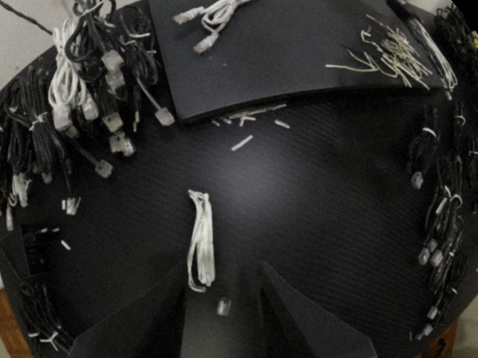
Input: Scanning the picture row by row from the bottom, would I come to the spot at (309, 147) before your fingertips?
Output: No.
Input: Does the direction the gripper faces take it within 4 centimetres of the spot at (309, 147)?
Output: no
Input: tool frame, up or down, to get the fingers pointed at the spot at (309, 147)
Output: The gripper should go up.
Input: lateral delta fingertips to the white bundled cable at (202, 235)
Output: Should be 1.4 centimetres to the left.
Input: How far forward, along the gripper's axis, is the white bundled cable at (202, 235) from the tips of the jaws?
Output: 3.2 centimetres forward.
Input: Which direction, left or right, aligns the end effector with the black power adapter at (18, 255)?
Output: The answer is left.
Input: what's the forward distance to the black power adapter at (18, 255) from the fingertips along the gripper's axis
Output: About 1.3 centimetres.
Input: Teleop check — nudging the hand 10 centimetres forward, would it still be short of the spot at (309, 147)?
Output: no
